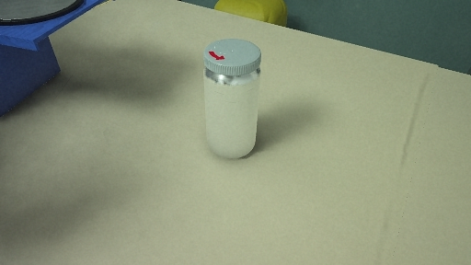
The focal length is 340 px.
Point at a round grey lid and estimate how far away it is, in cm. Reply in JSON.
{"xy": [227, 63], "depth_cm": 28.6}
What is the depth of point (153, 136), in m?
0.383
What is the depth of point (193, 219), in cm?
30.2
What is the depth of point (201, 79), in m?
0.472
